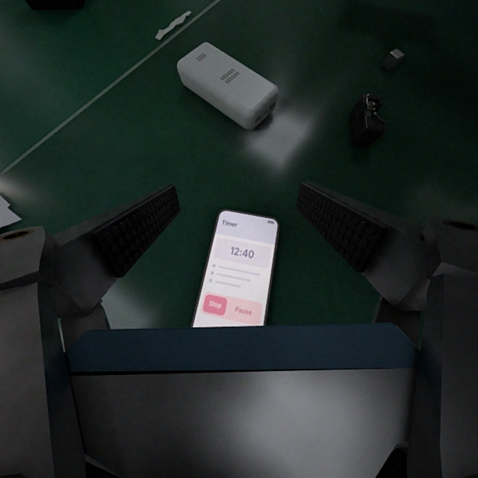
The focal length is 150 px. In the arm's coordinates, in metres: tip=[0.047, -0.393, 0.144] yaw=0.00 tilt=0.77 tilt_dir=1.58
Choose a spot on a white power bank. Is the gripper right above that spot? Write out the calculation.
White power bank: pixel (214, 66)
Where the gripper would land: (238, 217)
Gap right in the image ~ -0.030 m
Gap up in the image ~ 0.221 m
Image right, in the arm's axes = (cos(yaw), sin(yaw)) = (cos(0.00), sin(0.00)) = (1.000, 0.000)
Image up, in the arm's axes = (-sin(yaw), cos(yaw)) = (0.000, 1.000)
Move = gap right * image right + gap up * image up = -0.030 * (1.000, 0.000) + 0.221 * (0.000, 1.000) = (-0.030, 0.221) m
New position = tip + move = (0.047, -0.393) + (-0.030, 0.221) = (0.017, -0.172) m
Distance to move = sqrt((-0.030)**2 + 0.221**2) = 0.223 m
Lined up (within 0.02 m)? 0.223 >= 0.02, so no
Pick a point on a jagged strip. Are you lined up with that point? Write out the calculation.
Jagged strip: pixel (160, 33)
Where the gripper would land: (238, 217)
Gap right in the image ~ -0.136 m
Gap up in the image ~ 0.359 m
Image right, in the arm's axes = (cos(yaw), sin(yaw)) = (cos(0.00), sin(0.00)) = (1.000, 0.000)
Image up, in the arm's axes = (-sin(yaw), cos(yaw)) = (0.000, 1.000)
Move = gap right * image right + gap up * image up = -0.136 * (1.000, 0.000) + 0.359 * (0.000, 1.000) = (-0.136, 0.359) m
New position = tip + move = (0.047, -0.393) + (-0.136, 0.359) = (-0.089, -0.034) m
Distance to move = sqrt((-0.136)**2 + 0.359**2) = 0.384 m
Lined up (within 0.02 m)? 0.384 >= 0.02, so no
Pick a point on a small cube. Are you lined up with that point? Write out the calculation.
Small cube: pixel (396, 55)
Where the gripper would land: (238, 217)
Gap right in the image ~ 0.255 m
Gap up in the image ~ 0.264 m
Image right, in the arm's axes = (cos(yaw), sin(yaw)) = (cos(0.00), sin(0.00)) = (1.000, 0.000)
Image up, in the arm's axes = (-sin(yaw), cos(yaw)) = (0.000, 1.000)
Move = gap right * image right + gap up * image up = 0.255 * (1.000, 0.000) + 0.264 * (0.000, 1.000) = (0.255, 0.264) m
New position = tip + move = (0.047, -0.393) + (0.255, 0.264) = (0.302, -0.129) m
Distance to move = sqrt(0.255**2 + 0.264**2) = 0.367 m
Lined up (within 0.02 m)? 0.367 >= 0.02, so no
